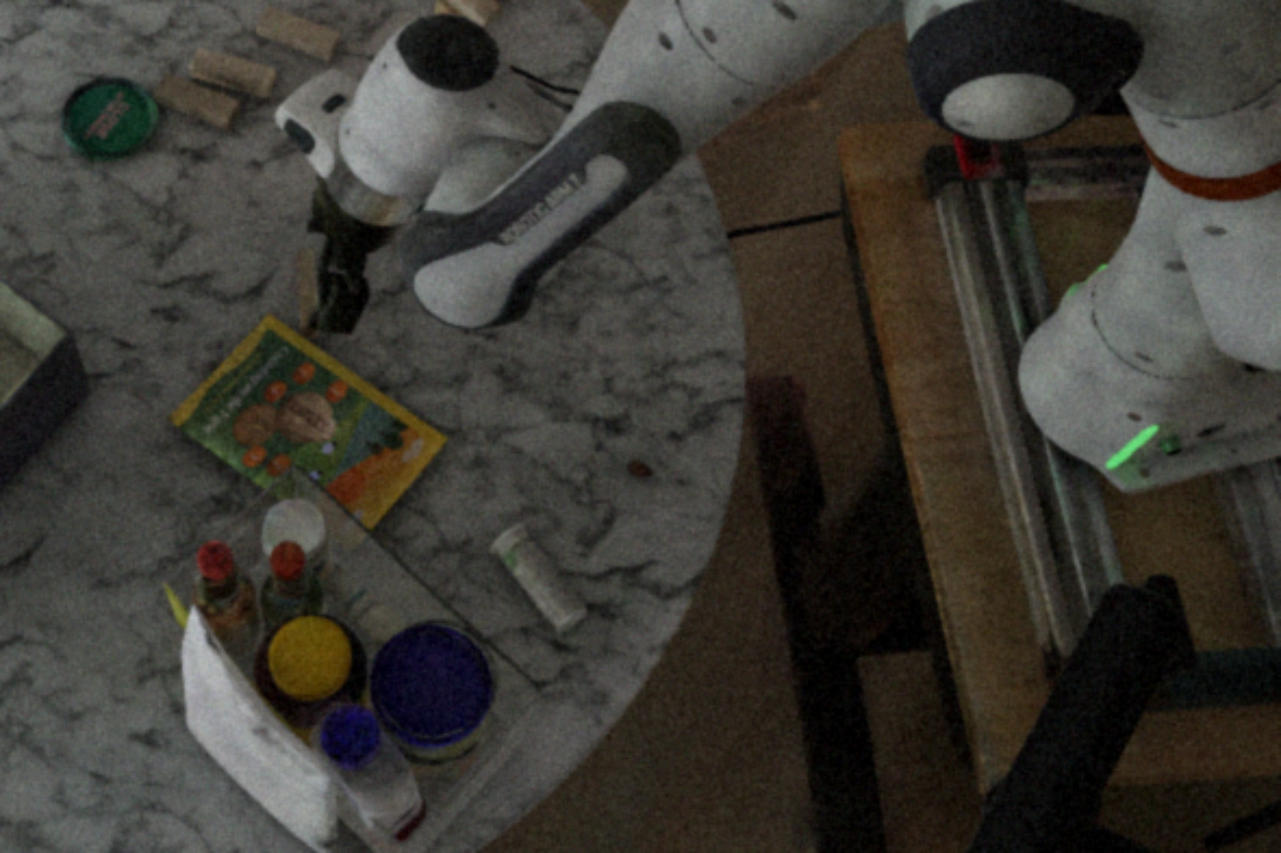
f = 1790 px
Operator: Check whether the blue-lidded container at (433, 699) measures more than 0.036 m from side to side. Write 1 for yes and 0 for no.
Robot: 1
